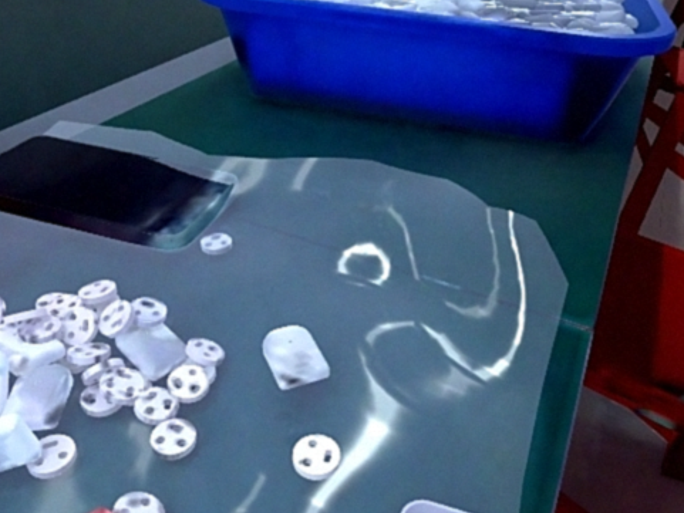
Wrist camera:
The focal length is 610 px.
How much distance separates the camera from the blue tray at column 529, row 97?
Approximately 47.5 cm.

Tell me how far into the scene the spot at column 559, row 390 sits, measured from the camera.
Close to 28.2 cm.

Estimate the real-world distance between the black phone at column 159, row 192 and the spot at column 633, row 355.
I get 65.2 cm.

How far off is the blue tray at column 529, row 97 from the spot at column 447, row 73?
Somewhere around 6.7 cm.

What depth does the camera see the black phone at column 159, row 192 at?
Maybe 37.9 cm.

